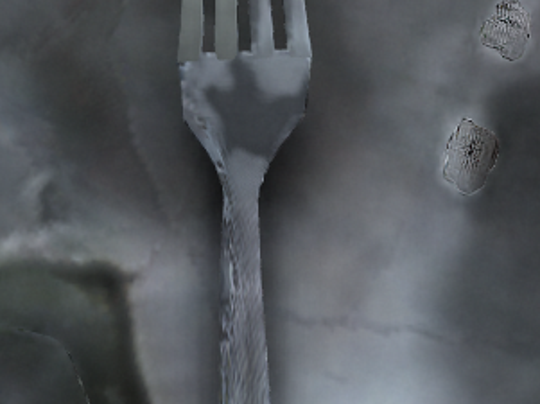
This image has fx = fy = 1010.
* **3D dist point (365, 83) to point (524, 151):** 0.035 m
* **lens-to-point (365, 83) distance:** 0.210 m
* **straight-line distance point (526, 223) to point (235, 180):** 0.057 m
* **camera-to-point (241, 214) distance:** 0.188 m
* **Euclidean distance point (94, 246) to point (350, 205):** 0.051 m
